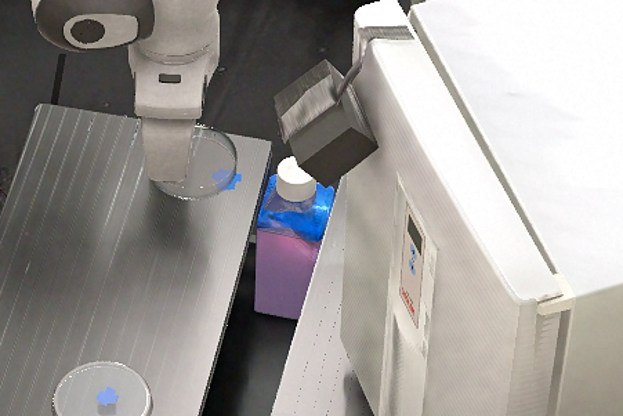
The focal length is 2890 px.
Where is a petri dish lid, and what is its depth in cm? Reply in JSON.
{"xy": [97, 391], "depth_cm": 273.1}
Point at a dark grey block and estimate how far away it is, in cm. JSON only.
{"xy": [322, 140], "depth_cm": 241.7}
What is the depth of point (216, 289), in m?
2.830
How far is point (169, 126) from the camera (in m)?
2.748
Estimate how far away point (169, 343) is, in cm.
278.4
